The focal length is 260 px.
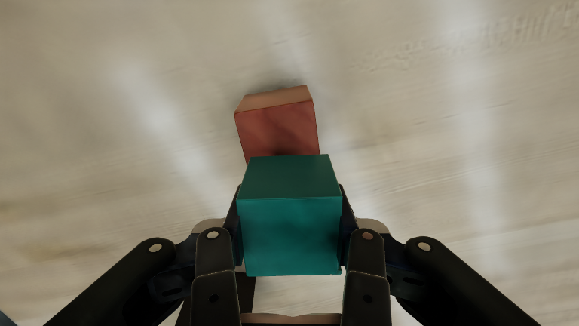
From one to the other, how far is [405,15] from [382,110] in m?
0.068

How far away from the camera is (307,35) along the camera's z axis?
0.186m

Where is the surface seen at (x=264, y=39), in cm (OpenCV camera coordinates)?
(-1.8, -8.9, 18.7)

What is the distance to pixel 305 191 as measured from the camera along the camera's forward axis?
111 millimetres

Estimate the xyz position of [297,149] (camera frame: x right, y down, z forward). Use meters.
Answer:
(0.005, -0.009, 0.170)

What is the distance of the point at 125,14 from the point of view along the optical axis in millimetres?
178

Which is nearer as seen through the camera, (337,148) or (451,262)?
(451,262)

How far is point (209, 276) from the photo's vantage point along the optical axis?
0.244 feet

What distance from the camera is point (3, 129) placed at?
212 mm

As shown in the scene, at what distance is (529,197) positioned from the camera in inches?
10.00

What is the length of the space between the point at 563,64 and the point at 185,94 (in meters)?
0.293

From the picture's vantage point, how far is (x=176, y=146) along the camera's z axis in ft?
0.729

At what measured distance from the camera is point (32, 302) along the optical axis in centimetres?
30.6

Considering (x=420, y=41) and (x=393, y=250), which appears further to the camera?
(x=420, y=41)

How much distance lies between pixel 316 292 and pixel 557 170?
0.270 m

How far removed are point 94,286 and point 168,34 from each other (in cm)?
17.0

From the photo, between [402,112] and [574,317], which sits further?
[574,317]
